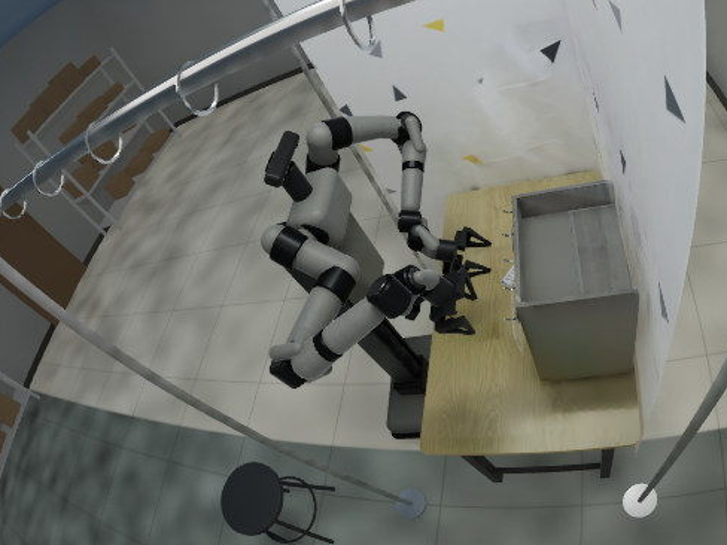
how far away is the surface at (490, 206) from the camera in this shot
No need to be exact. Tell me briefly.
The depth of the surface at (490, 206) is 163 cm.

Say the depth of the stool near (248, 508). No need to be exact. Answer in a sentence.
Along the camera's viewing axis, the stool near (248, 508) is 163 cm out.

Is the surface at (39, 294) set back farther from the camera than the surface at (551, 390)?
no

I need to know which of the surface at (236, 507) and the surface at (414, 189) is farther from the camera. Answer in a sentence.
Of the surface at (236, 507) and the surface at (414, 189), the more remote from the camera is the surface at (236, 507).

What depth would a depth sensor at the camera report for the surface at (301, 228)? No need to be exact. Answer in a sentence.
The z-distance from the camera to the surface at (301, 228) is 109 cm.

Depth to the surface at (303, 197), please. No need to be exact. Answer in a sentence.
The surface at (303, 197) lies at roughly 110 cm from the camera.

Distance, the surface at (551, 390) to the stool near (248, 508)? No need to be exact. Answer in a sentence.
The vector from the surface at (551, 390) to the stool near (248, 508) has a length of 128 cm.

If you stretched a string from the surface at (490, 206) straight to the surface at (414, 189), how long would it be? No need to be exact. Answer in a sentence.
Measured in 3D, the distance from the surface at (490, 206) to the surface at (414, 189) is 54 cm.

